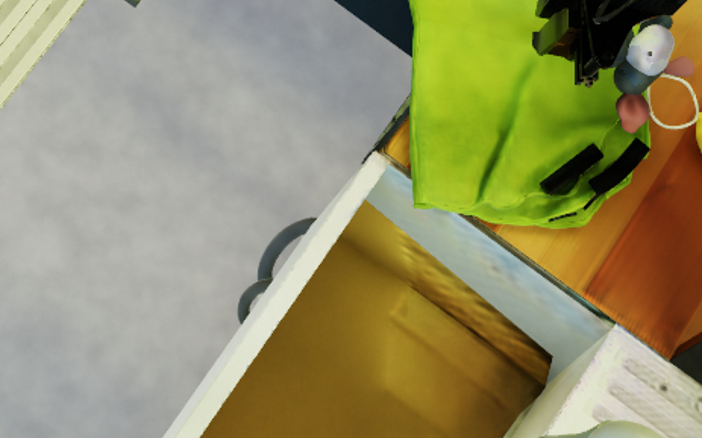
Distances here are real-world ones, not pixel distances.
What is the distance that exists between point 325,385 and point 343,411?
1.8 centimetres

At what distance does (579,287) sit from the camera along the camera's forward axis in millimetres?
1644

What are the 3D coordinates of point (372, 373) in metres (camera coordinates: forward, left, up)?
(1.689, -0.012, -0.088)

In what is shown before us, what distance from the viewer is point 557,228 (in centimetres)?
164.7

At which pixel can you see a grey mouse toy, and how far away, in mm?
[633,59], 1625 mm

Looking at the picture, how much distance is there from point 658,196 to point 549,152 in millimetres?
73

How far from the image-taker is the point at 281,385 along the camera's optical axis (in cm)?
166.8

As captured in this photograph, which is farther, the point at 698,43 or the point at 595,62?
the point at 698,43

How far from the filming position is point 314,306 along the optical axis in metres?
1.693

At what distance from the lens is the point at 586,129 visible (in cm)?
166.8

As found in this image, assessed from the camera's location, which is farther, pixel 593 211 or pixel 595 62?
pixel 593 211

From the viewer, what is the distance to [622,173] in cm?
166.4

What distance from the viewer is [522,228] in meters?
1.646

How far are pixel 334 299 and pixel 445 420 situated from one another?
0.094 metres

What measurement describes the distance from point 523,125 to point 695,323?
0.147m

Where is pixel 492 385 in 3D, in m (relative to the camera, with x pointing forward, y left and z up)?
(1.711, -0.081, -0.096)

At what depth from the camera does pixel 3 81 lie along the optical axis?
61.83 inches

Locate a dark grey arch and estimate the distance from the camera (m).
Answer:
(288, 235), 1.838 m

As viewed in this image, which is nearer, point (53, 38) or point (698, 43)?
point (53, 38)
